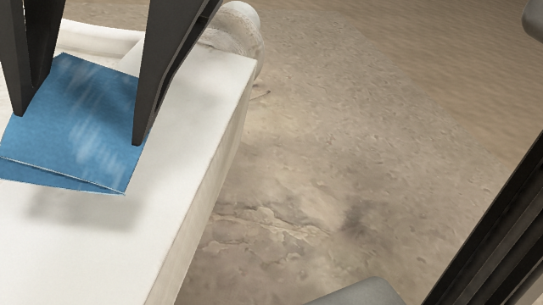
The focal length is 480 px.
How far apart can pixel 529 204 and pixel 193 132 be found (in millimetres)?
474

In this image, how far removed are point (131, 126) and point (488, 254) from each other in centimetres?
60.4

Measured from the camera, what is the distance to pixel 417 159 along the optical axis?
1.86m

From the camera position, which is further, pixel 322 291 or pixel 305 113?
pixel 305 113

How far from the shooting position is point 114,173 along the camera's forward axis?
194 millimetres

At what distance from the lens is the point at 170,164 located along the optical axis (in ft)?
0.89

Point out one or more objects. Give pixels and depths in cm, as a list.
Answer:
- blue folded sheet (88,137): 19.9 cm

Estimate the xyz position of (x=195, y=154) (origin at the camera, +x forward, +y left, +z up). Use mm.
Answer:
(284, 44, -1)

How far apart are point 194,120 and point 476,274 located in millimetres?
533

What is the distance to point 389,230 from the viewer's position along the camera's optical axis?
1.52 metres

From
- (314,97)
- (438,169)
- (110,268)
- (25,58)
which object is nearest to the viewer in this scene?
(25,58)

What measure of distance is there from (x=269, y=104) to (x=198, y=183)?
1687 mm

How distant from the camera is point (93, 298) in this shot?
202 millimetres

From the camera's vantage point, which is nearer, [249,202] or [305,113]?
[249,202]

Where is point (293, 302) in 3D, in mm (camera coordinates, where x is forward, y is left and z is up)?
(1239, -55, -383)

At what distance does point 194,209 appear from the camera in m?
0.27

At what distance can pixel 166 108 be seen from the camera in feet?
1.02

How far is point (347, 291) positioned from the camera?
3.456 ft
